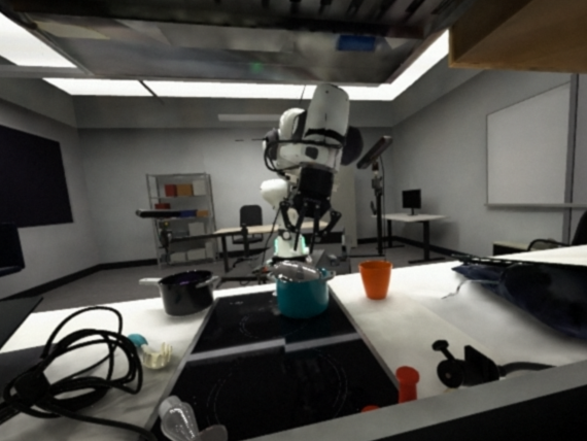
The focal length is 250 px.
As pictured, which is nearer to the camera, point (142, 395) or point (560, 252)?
point (142, 395)

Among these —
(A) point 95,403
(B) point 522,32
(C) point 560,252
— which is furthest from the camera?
(C) point 560,252

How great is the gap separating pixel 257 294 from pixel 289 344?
0.895 feet

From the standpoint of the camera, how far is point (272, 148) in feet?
3.142

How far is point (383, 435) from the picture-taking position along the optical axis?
0.456 feet

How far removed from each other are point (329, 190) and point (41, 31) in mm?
604

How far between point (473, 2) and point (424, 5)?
8.7 centimetres

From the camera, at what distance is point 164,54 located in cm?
60.0

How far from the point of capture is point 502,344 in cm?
34.8

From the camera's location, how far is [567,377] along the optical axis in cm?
15.7

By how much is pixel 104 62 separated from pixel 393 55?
0.659 metres

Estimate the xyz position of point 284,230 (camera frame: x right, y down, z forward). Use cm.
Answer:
(-2.4, 5.4, 126.7)

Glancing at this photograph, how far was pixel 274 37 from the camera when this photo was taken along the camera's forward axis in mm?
544

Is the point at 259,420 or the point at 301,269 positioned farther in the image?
the point at 301,269

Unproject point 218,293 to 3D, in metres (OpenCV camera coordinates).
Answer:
(-0.198, 0.207, 0.731)

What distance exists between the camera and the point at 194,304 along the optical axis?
58.9 cm

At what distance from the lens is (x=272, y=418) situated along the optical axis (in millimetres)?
274
